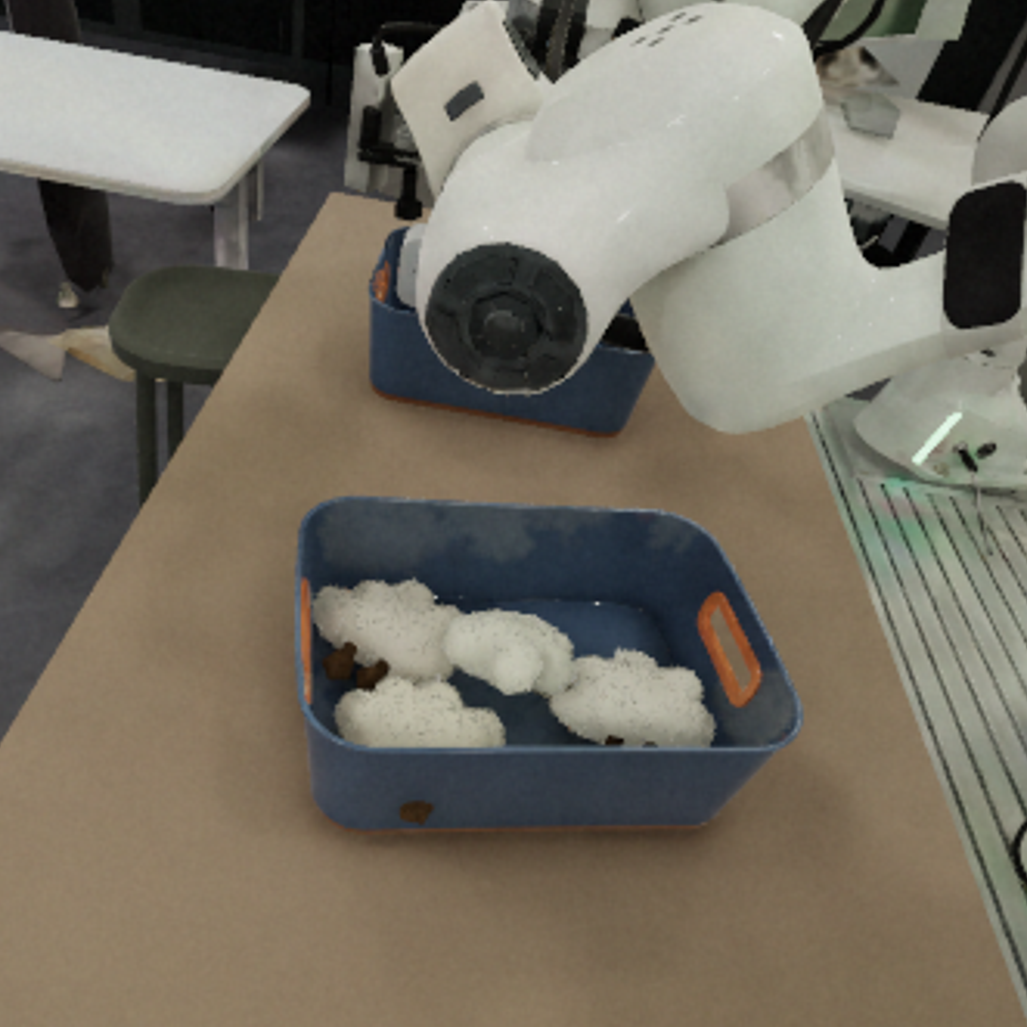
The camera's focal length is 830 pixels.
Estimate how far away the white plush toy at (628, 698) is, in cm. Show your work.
Physical size ≈ 9.6 cm
Edge pixels: (552, 698), (700, 698)
Size in the image = 700 - 552 = 148 px
Depth = focal length * physical size / size in the image = 830 * 9.6 / 148 = 53.8 cm
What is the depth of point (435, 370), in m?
0.776
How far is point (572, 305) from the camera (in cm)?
33.2
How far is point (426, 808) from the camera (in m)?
0.453
